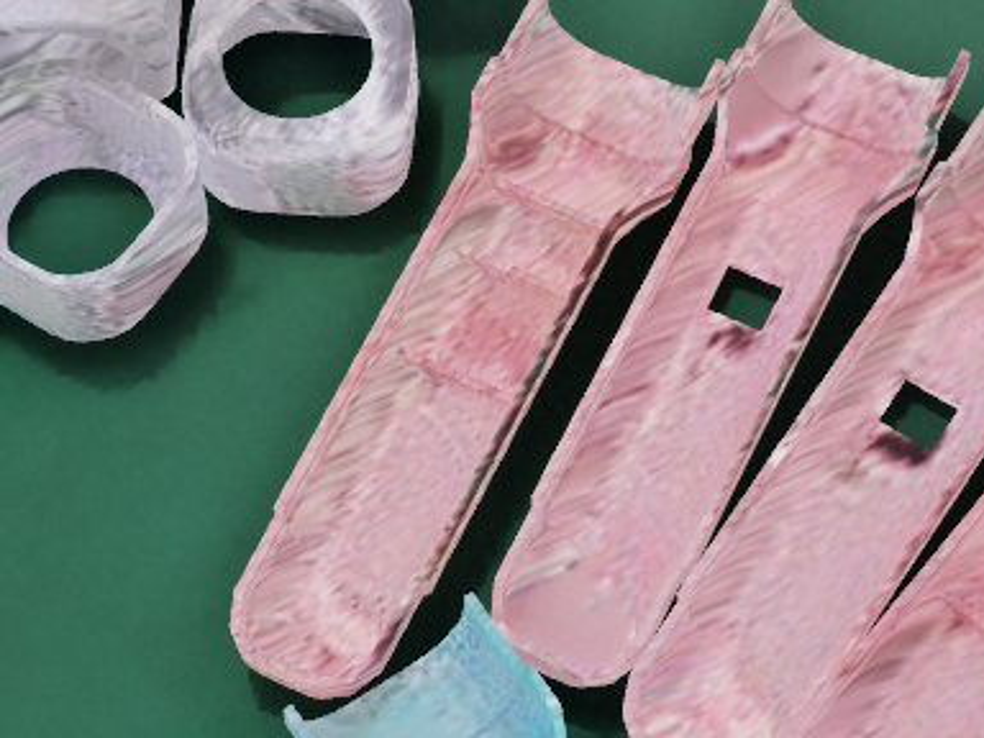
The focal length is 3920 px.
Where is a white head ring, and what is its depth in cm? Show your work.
Position in the image: (144, 137)
Opposite edges: (103, 69), (103, 337)
Apparent size = 337 - 69 = 268 px
True size ≈ 3.1 cm
Depth = focal length × true size / apparent size = 3920 × 3.1 / 268 = 45.3 cm
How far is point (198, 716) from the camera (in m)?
0.437
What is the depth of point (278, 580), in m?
0.440
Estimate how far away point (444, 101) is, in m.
0.473
